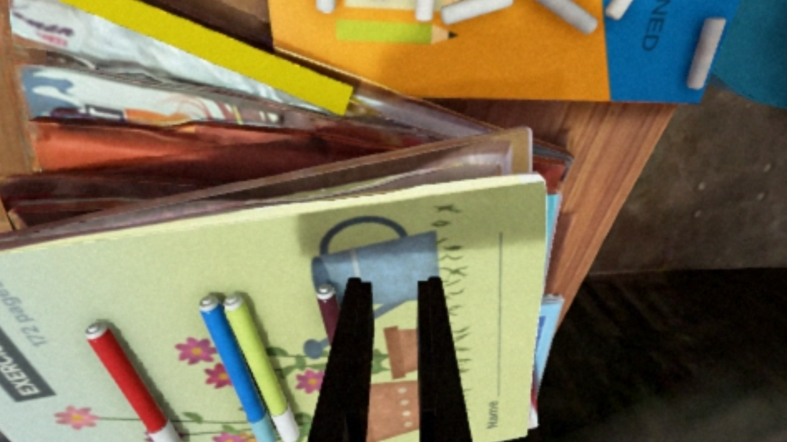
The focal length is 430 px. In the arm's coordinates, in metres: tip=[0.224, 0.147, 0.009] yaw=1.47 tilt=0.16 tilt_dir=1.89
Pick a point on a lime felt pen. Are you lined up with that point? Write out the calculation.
Lime felt pen: at (235, 311)
Where the gripper would land: (383, 235)
Gap right in the picture ≈ -0.059 m
Gap up in the picture ≈ -0.025 m
Picture right, in the arm's axes = (cos(yaw), sin(yaw)) = (cos(1.47), sin(1.47)) = (0.101, 0.995)
Picture up, in the arm's axes = (-sin(yaw), cos(yaw)) = (-0.995, 0.101)
Move = gap right · picture right + gap up · picture up = -0.059 · (0.101, 0.995) + (-0.025) · (-0.995, 0.101) = (0.019, -0.061) m
Goal = tip + move = (0.224, 0.147) + (0.019, -0.061) = (0.243, 0.086) m
Length of the move = √(0.019² + (-0.061)²) = 0.064 m
Lined up (within 0.02 m)? 0.064 ≥ 0.02, so no
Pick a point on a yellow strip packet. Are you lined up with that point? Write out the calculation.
Yellow strip packet: at (192, 35)
Where the gripper would land: (383, 235)
Gap right in the picture ≈ -0.074 m
Gap up in the picture ≈ 0.064 m
Picture right, in the arm's axes = (cos(yaw), sin(yaw)) = (cos(1.47), sin(1.47)) = (0.101, 0.995)
Picture up, in the arm's axes = (-sin(yaw), cos(yaw)) = (-0.995, 0.101)
Move = gap right · picture right + gap up · picture up = -0.074 · (0.101, 0.995) + 0.064 · (-0.995, 0.101) = (-0.071, -0.067) m
Goal = tip + move = (0.224, 0.147) + (-0.071, -0.067) = (0.153, 0.080) m
Length of the move = √((-0.071)² + (-0.067)²) = 0.098 m
Lined up (within 0.02 m)? 0.098 ≥ 0.02, so no
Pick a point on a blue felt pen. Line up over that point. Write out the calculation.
Blue felt pen: at (238, 376)
Where the gripper would land: (383, 235)
Gap right in the picture ≈ -0.064 m
Gap up in the picture ≈ -0.062 m
Picture right, in the arm's axes = (cos(yaw), sin(yaw)) = (cos(1.47), sin(1.47)) = (0.101, 0.995)
Picture up, in the arm's axes = (-sin(yaw), cos(yaw)) = (-0.995, 0.101)
Move = gap right · picture right + gap up · picture up = -0.064 · (0.101, 0.995) + (-0.062) · (-0.995, 0.101) = (0.055, -0.070) m
Goal = tip + move = (0.224, 0.147) + (0.055, -0.070) = (0.279, 0.077) m
Length of the move = √(0.055² + (-0.070)²) = 0.089 m
Already lined up (within 0.02 m)? 0.089 ≥ 0.02, so no
